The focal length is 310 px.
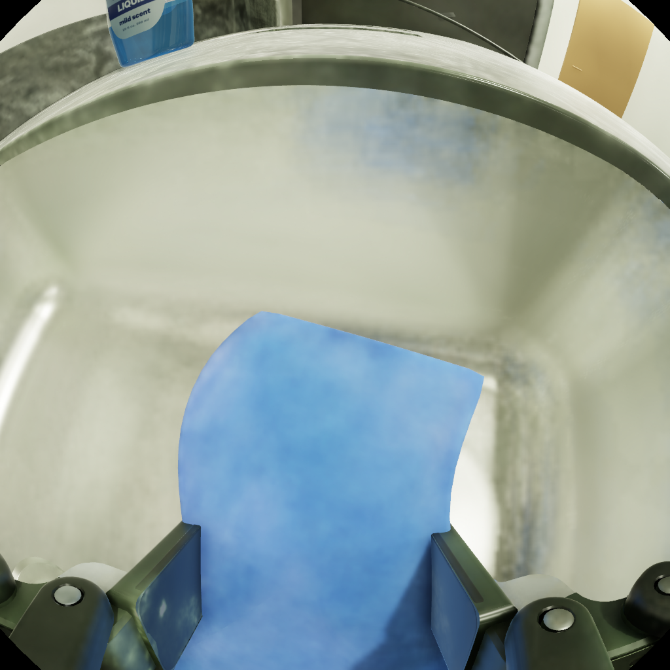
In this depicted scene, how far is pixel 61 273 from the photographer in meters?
0.177

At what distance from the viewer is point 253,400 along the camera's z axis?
6.8cm

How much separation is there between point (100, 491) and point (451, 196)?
0.756 ft

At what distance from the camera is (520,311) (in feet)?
0.454

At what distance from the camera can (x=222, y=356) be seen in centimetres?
7.3

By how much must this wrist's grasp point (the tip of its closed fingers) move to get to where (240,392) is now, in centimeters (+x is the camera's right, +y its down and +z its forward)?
(-1.8, -4.1, 0.4)

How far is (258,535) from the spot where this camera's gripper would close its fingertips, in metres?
0.021

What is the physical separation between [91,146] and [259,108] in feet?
0.295

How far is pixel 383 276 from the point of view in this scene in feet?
0.460

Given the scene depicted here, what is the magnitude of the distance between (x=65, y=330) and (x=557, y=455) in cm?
34.2

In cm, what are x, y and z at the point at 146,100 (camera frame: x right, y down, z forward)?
(-7.0, -8.7, 7.5)

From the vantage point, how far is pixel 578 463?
0.107 metres

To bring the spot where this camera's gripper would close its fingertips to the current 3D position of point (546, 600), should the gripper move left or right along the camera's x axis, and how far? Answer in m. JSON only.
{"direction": "right", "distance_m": 0.033}

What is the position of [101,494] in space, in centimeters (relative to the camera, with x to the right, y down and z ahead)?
(-13.6, 9.3, 12.5)

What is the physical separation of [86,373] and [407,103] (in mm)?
233

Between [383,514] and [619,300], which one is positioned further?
[619,300]

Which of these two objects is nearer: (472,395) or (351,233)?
(472,395)

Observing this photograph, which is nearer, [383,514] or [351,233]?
[383,514]

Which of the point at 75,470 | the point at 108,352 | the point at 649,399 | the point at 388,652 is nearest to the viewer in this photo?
the point at 388,652

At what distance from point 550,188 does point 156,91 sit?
0.147 meters

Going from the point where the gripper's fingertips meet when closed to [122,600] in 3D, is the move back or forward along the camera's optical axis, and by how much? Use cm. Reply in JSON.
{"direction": "back", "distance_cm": 3.9}

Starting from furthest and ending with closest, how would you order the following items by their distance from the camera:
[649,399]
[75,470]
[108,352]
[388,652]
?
1. [108,352]
2. [75,470]
3. [649,399]
4. [388,652]

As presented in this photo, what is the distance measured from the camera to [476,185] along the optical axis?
0.301 feet

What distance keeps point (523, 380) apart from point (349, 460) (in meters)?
0.142

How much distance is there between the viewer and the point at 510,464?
13.8 centimetres

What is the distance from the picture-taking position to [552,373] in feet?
0.462

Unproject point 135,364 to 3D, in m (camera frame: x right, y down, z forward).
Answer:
(-0.127, 0.019, 0.166)
